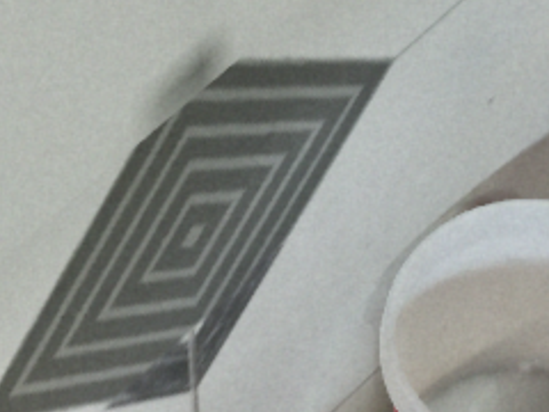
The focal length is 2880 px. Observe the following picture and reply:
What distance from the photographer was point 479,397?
6.139 ft

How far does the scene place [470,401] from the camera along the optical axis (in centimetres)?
186.9

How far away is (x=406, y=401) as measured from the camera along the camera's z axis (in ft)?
5.474

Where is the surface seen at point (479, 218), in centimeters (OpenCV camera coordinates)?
(12.3, 0.8, 173.5)

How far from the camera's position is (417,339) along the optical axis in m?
1.790

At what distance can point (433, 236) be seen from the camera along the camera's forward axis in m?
1.719

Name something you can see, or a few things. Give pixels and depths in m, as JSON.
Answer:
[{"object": "magenta bucket", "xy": [540, 387], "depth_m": 1.875}]

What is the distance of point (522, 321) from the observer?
1838mm

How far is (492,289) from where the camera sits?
1.804m

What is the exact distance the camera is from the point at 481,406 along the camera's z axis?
6.127 ft
